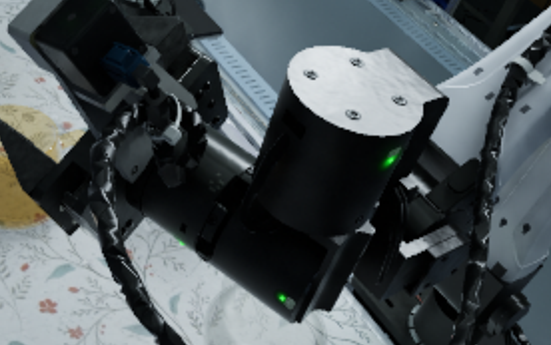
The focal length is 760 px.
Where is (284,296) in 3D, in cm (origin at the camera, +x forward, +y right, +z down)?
(34.3, 0.4, 5.7)

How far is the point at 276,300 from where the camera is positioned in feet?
1.138

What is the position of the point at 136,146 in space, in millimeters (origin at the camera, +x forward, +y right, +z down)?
(350, -65, -12)

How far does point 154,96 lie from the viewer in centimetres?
29.8

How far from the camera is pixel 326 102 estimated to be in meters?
0.293

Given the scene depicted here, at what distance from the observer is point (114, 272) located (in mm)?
256

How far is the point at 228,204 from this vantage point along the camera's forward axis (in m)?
0.361

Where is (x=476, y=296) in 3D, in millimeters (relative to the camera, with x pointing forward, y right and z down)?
(338, 89, 55)

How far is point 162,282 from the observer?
2.314 ft

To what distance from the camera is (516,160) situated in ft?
1.342

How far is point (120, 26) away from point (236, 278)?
13.0 cm

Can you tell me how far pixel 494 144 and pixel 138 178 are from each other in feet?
0.574

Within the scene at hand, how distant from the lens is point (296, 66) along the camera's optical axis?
0.306 m

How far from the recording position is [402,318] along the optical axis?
2.427 ft
